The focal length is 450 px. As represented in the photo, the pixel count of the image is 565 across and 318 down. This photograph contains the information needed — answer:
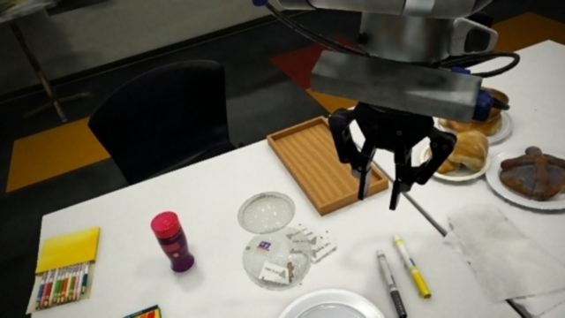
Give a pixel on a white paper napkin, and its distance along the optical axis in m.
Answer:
[540,283], 0.721 m

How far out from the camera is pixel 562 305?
27.23 inches

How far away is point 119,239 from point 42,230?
209 millimetres

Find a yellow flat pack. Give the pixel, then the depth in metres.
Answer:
(56, 259), 0.936 metres

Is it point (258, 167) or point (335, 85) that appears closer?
point (335, 85)

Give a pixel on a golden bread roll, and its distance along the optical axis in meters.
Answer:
[476,147], 0.919 meters

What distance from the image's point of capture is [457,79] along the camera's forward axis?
1.177 ft

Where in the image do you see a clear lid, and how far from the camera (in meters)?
[272,204], 0.926 meters

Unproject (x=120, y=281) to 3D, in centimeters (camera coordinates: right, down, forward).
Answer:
(-31.3, 23.6, 87.4)

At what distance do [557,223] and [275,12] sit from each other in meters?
0.671

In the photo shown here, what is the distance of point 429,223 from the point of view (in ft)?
2.840

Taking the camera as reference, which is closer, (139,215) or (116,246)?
(116,246)

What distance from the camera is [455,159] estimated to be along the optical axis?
0.926 m

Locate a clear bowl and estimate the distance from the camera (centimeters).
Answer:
[285,251], 85.1 centimeters

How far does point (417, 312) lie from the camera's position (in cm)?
72.1

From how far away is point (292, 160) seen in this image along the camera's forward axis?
1.081 m

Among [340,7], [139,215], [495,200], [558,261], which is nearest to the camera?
[340,7]

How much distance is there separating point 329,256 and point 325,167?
0.844 ft

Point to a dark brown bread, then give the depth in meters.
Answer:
[534,173], 0.875 meters

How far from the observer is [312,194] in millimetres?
946

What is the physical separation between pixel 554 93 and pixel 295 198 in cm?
72.4

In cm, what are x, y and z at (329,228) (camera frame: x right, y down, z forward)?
(9.4, 13.7, 89.6)

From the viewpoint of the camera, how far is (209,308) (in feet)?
2.593
